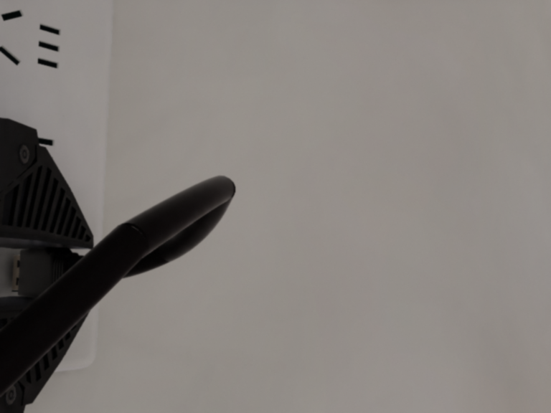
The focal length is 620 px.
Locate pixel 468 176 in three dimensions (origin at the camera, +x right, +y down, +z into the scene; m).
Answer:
(0.148, -0.023, 0.475)

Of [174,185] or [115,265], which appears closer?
[115,265]

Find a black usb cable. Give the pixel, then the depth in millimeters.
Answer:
(191,214), 93 millimeters

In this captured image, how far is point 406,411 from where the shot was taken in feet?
1.300

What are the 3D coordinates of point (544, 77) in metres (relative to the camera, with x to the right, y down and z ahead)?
(0.263, -0.126, 0.605)

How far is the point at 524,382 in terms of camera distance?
0.532 metres

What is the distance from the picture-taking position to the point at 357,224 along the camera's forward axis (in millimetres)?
368

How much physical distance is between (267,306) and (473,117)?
268mm

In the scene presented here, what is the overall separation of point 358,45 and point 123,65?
0.564 ft

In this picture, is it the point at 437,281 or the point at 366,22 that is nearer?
the point at 366,22

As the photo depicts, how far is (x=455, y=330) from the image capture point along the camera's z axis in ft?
1.471

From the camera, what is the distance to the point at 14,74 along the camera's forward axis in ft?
0.716

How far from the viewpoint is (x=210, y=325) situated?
28.2 cm

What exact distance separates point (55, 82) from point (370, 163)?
207mm

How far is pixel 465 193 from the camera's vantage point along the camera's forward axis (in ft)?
1.544

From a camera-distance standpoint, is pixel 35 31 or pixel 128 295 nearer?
pixel 35 31

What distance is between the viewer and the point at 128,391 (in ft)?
0.818

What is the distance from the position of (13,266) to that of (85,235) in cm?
3.8
